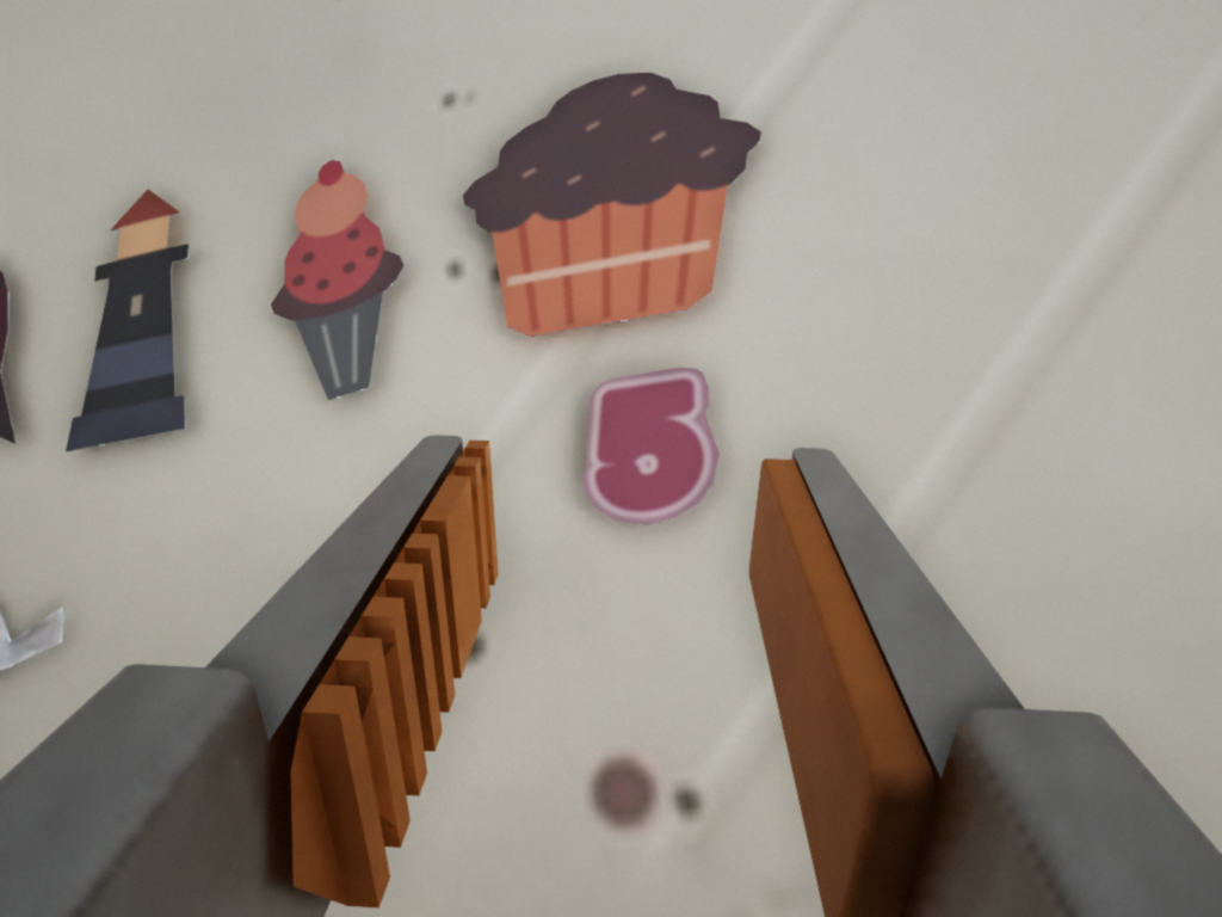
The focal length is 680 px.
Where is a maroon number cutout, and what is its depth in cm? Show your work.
Pixel: (673, 449)
Edge pixels: (636, 374), (660, 521)
Apparent size = √((660 - 636)² + (521 - 374)²) = 149 px
Physical size ≈ 2.4 cm
Distance from the camera = focal length × physical size / apparent size = 680 × 2.4 / 149 = 11.0 cm
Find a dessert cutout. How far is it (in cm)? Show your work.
Pixel: (339, 317)
Edge pixels: (316, 369), (363, 182)
Apparent size = √((363 - 316)² + (369 - 182)²) = 193 px
Physical size ≈ 3.7 cm
Distance from the camera = focal length × physical size / apparent size = 680 × 3.7 / 193 = 13.0 cm
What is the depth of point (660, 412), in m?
0.107
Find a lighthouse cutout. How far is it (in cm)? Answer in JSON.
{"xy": [143, 392], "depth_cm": 12.6}
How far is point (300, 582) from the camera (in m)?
0.047
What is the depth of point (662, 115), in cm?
12.0
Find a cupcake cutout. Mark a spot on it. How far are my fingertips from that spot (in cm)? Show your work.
Where the fingertips would meet: pixel (623, 511), depth ≈ 7.2 cm
Cupcake cutout: pixel (639, 197), depth ≈ 11.7 cm
Forward = object depth - fingertip depth = 11.7 - 7.2 = 4.5 cm
Right of the fingertips ≈ 0.3 cm
Down from the fingertips ≈ -5.0 cm
Straight-line distance = √(forward² + right² + down²) = √(4.5² + 0.3² + (-5.0)²) = 6.7 cm
